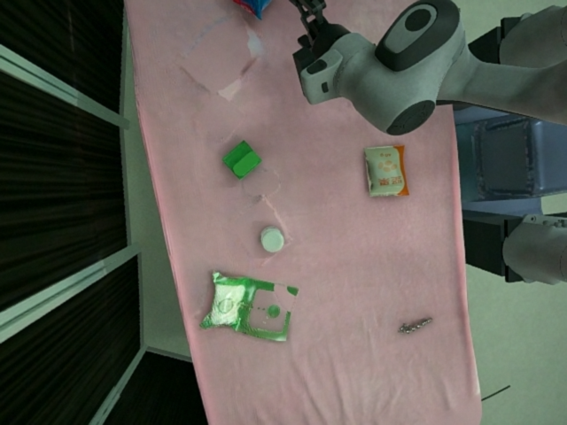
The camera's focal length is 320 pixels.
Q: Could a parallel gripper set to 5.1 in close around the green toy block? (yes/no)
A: yes
